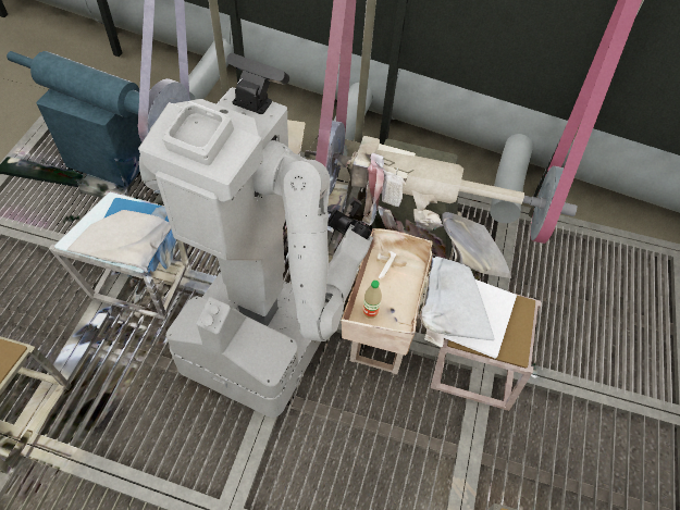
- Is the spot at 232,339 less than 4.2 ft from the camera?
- no
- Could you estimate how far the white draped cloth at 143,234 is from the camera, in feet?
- It's roughly 8.0 ft from the lens.
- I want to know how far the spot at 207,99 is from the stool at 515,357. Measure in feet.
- Roughly 7.8 ft in a straight line.
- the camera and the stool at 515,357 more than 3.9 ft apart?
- yes
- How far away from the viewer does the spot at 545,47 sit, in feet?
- It's about 8.5 ft away.
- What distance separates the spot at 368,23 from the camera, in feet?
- Roughly 8.2 ft.
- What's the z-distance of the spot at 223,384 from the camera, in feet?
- About 7.6 ft from the camera.
